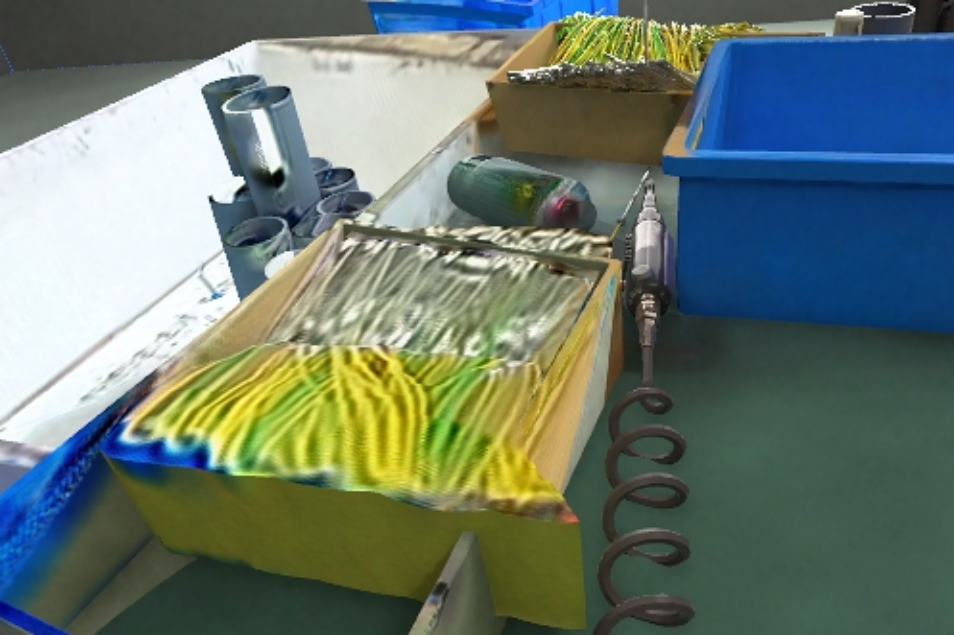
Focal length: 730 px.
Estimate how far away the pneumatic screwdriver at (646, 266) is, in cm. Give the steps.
Actual span: about 4.4 cm
Endpoints: (624, 266), (673, 266)
Apparent span = 673 - 624 = 49 px
Distance = focal length * actual span / apparent span = 730 * 4.4 / 49 = 65.6 cm
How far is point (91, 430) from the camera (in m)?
0.43
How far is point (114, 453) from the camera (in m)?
0.40
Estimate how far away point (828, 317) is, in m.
0.59
